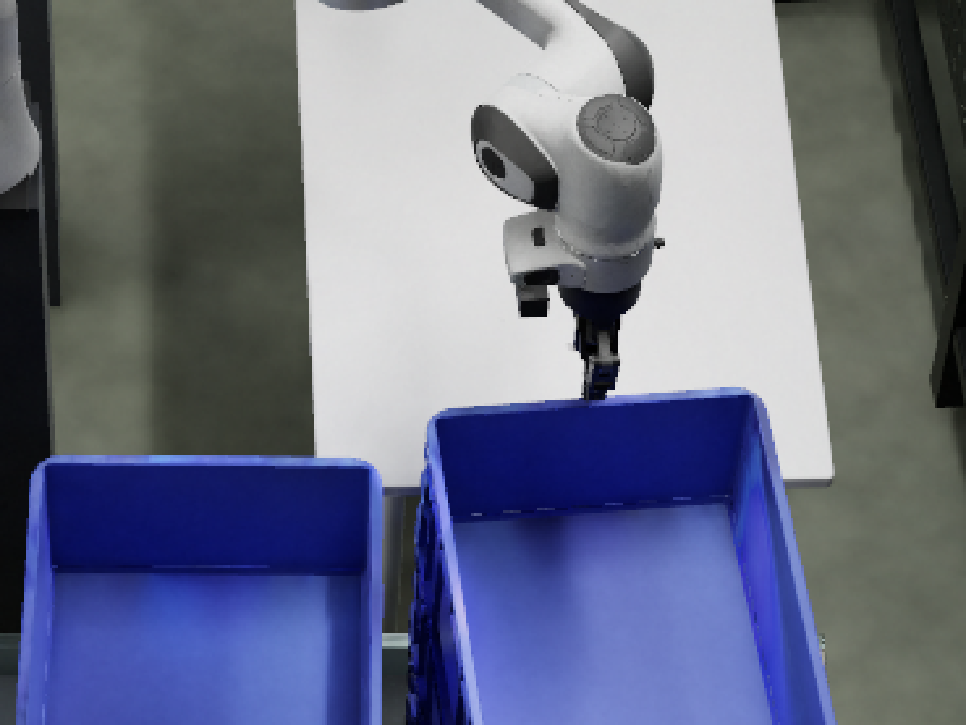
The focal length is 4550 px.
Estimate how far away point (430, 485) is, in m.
4.16
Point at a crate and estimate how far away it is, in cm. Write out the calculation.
Pixel: (663, 705)
Edges: (434, 660), (808, 602)
Apparent span = sqrt((808 - 434)^2 + (660 - 602)^2) = 378 px
Real span ≈ 35.2 cm
Depth = focal length * real span / apparent span = 4550 * 35.2 / 378 = 423.7 cm
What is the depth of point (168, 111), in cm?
568.6
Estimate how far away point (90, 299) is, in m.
5.51
